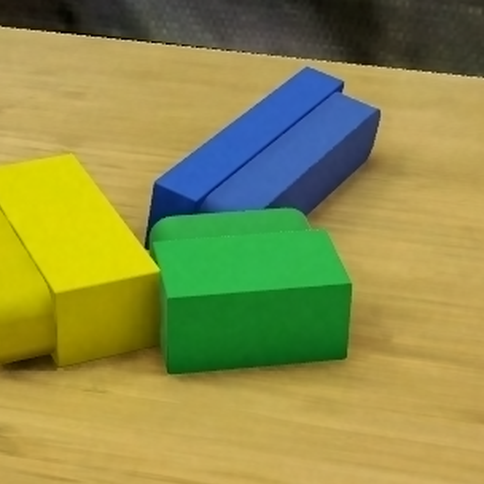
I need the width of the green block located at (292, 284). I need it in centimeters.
About 6.5 centimetres.
